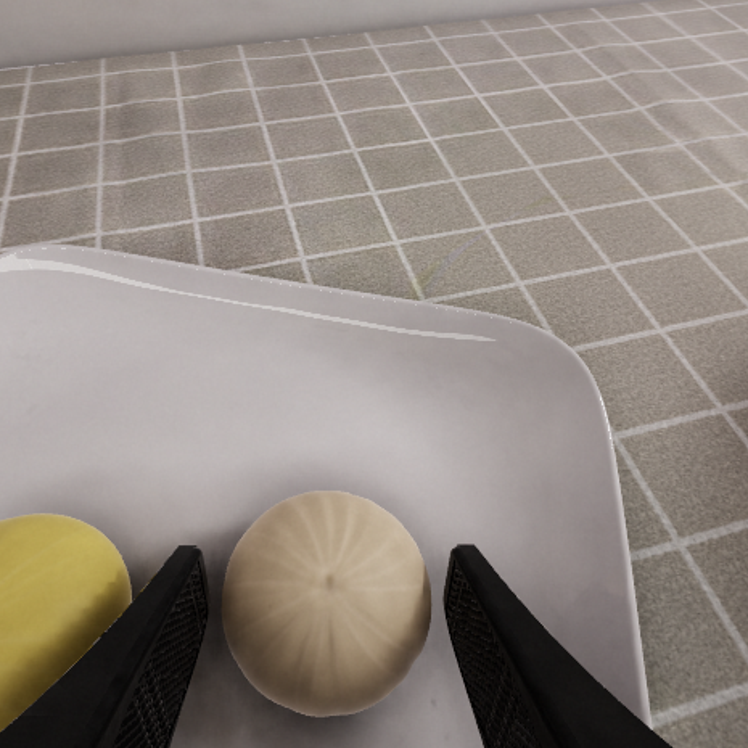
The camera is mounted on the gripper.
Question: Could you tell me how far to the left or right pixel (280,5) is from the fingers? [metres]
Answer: Left: 0.033 m

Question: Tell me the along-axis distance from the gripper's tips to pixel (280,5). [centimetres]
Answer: 29.8 cm

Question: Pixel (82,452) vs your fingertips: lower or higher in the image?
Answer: Higher

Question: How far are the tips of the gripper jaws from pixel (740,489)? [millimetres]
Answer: 151 mm

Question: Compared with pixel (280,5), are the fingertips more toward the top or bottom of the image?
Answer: Bottom

